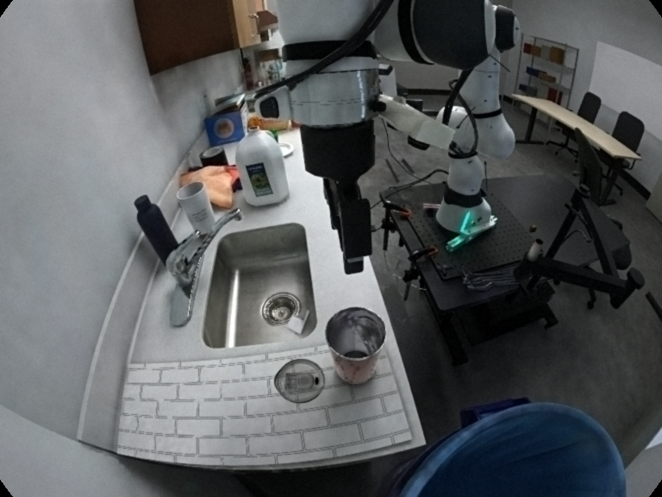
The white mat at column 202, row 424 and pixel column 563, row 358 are 1832 mm apart.
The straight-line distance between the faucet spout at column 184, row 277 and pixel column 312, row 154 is 533 mm.
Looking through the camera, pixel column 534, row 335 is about 1318 mm away.
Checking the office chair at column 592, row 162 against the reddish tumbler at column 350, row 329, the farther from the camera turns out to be the office chair.
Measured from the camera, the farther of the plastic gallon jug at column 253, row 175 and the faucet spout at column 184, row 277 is the plastic gallon jug.
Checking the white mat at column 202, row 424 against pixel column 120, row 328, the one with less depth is the white mat at column 202, row 424.
